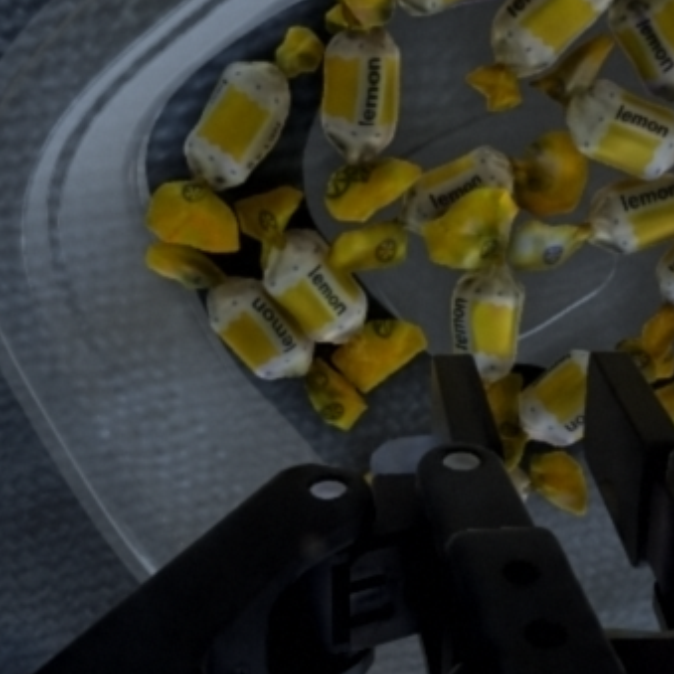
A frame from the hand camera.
Operator: the depth at the sweet seen at (498,327)?
Robot: 19.9 centimetres
Operator: Of the spot at pixel (505,64) and the spot at pixel (531,605), is the latter farther from the camera?
Robot: Nope
Operator: Please verify whether the lens is less than 8.5 centimetres from the spot at pixel (203,173).
Robot: Nope
